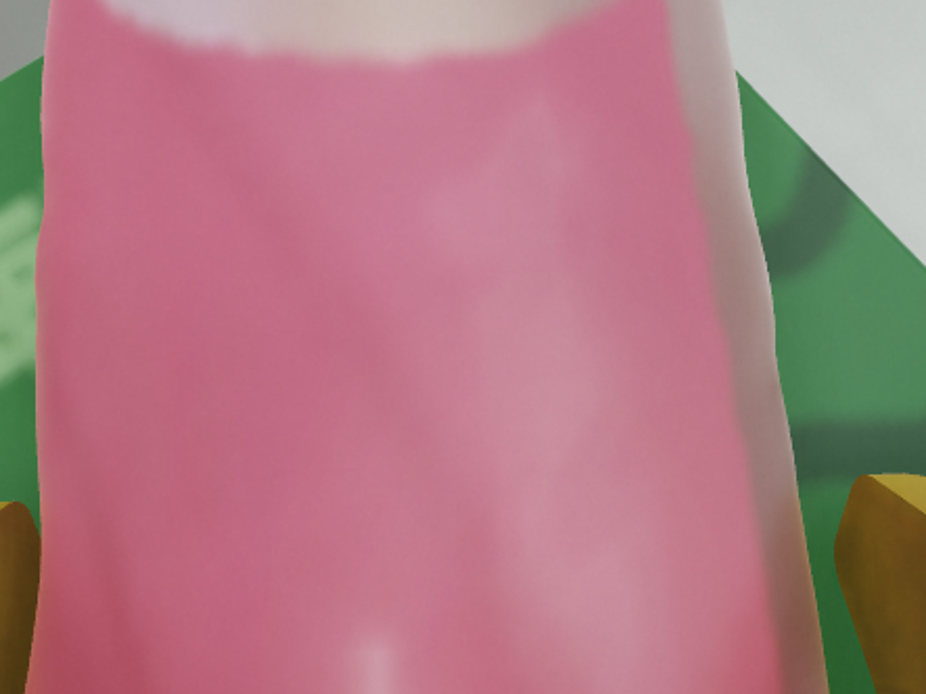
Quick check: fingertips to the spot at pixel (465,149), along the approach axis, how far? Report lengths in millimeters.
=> 6 mm
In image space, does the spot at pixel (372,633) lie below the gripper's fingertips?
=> yes
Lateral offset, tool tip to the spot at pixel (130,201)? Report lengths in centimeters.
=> left by 2.9 cm
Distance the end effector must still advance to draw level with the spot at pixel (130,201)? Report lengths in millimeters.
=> 8 mm
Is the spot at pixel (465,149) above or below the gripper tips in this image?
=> above
